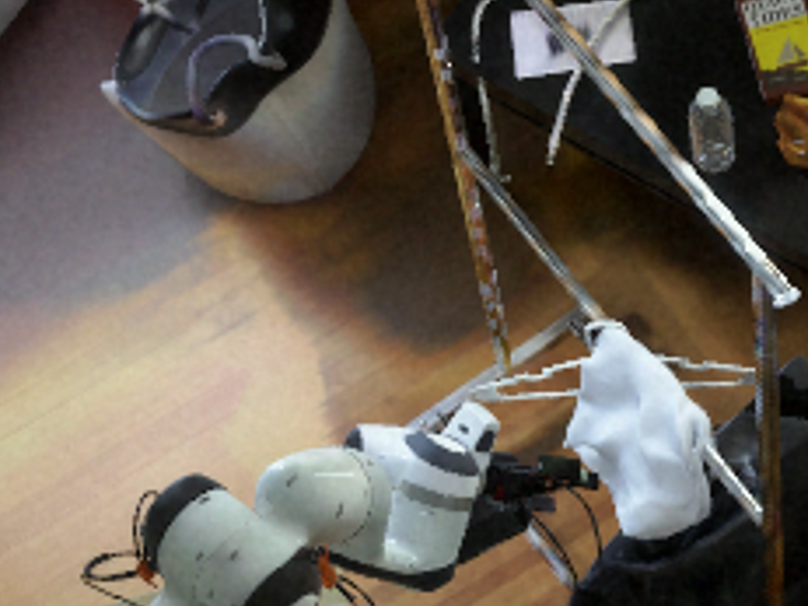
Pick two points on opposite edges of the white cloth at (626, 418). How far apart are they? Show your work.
True size ~ 25.4 cm
Opposite edges: (588, 361), (696, 521)
Size in pixels = sqrt((696 - 588)**2 + (521 - 361)**2) = 193 px
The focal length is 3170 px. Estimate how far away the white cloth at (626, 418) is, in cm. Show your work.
Depth = focal length * true size / size in pixels = 3170 * 25.4 / 193 = 417.2 cm
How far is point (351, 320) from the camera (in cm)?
513.7
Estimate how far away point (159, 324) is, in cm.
516.5
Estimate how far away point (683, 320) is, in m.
5.086
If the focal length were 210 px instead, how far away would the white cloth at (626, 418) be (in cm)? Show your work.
Depth = focal length * true size / size in pixels = 210 * 25.4 / 193 = 27.6 cm
